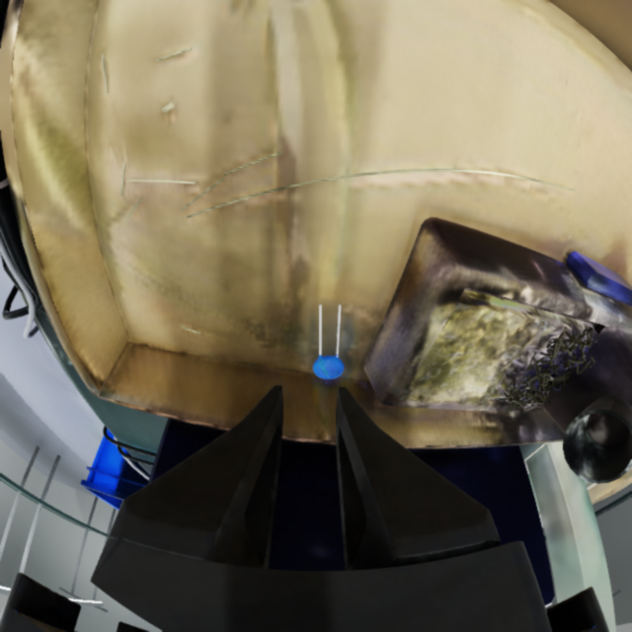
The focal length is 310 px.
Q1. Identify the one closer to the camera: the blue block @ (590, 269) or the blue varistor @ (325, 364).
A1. blue block

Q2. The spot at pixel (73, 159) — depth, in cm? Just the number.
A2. 7.0

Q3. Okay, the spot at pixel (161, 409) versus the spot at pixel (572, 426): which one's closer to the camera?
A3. spot at pixel (572, 426)

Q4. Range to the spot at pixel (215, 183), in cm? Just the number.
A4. 8.3

